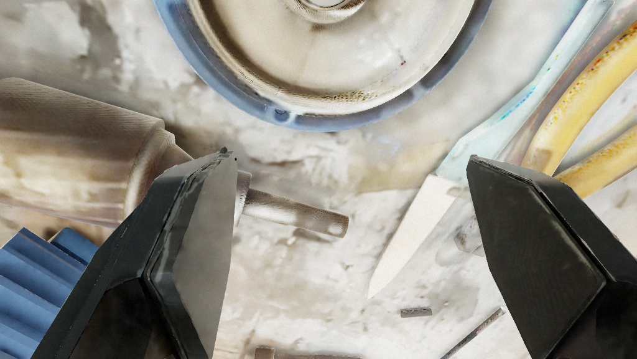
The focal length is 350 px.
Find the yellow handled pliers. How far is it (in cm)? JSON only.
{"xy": [572, 114], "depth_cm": 14.5}
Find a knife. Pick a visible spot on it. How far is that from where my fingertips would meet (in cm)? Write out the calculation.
Where the fingertips would meet: at (349, 159), depth: about 10.4 cm
Knife: at (399, 246), depth: about 19.3 cm
Forward = object depth - fingertip depth = 19.3 - 10.4 = 8.9 cm
Right of the fingertips: about 3.5 cm
Down from the fingertips: about 4.2 cm
Total distance = sqrt(forward^2 + right^2 + down^2) = sqrt(8.9^2 + 3.5^2 + 4.2^2) = 10.4 cm
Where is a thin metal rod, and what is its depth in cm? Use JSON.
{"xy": [497, 315], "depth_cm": 22.5}
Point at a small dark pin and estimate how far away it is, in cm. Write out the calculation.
Pixel: (422, 311)
Edges: (400, 314), (432, 312)
Apparent span = sqrt((432 - 400)^2 + (314 - 312)^2) = 32 px
Real span: about 2.0 cm
Depth = focal length * real span / apparent span = 350 * 2.0 / 32 = 21.9 cm
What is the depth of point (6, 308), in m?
0.136
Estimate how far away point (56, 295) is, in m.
0.153
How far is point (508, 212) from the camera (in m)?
0.080
